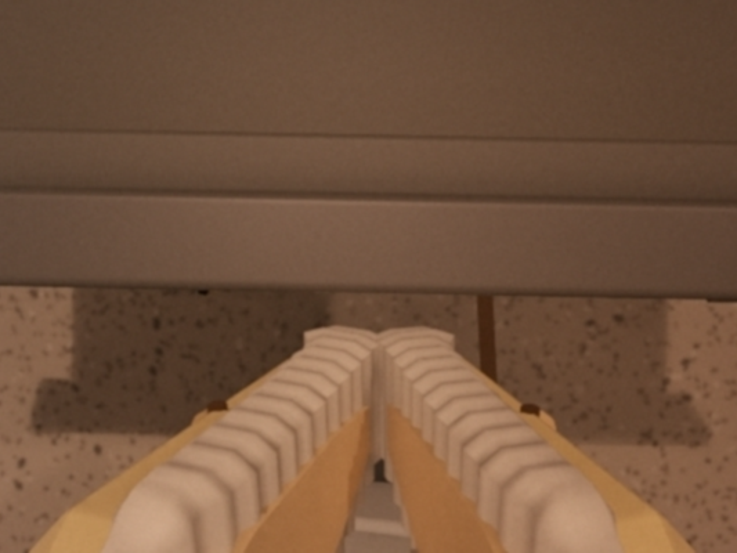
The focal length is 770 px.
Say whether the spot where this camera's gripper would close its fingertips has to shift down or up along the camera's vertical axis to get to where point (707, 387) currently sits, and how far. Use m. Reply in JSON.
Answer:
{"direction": "down", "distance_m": 0.113}

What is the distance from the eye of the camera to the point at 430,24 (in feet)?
0.79

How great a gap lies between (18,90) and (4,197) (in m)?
0.12

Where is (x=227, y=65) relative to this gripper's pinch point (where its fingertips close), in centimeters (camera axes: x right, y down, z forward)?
(-4.7, -8.8, 7.4)

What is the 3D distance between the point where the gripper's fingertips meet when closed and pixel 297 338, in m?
0.77

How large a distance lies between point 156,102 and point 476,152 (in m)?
0.13

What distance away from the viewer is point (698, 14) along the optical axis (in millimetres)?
237

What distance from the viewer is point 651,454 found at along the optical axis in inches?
36.36

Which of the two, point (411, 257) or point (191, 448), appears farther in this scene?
point (411, 257)

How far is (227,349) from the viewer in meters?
0.94

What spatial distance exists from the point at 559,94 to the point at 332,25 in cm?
7.4

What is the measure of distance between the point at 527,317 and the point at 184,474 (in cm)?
86.3

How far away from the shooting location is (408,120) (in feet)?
0.79

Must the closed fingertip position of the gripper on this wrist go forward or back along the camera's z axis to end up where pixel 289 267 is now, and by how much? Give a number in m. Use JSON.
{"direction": "back", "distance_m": 0.031}

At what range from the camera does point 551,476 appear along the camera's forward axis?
8.7cm

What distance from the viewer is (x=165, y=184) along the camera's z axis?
0.506 feet

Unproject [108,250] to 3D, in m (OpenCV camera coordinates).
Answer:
(-0.047, -0.005, 0.140)

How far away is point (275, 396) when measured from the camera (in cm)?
11.7

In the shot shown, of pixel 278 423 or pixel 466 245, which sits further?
pixel 466 245

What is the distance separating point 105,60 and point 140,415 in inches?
30.21

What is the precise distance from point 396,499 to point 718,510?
0.92m

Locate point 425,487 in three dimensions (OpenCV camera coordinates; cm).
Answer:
(0.9, 3.3, 12.0)

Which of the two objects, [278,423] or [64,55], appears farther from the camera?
[64,55]

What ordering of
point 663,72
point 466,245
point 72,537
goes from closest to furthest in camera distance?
point 72,537 → point 466,245 → point 663,72

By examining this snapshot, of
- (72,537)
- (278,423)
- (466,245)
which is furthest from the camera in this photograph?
(466,245)

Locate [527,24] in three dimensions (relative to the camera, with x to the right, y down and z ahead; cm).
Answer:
(5.0, -7.9, 23.9)

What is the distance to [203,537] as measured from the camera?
0.09m
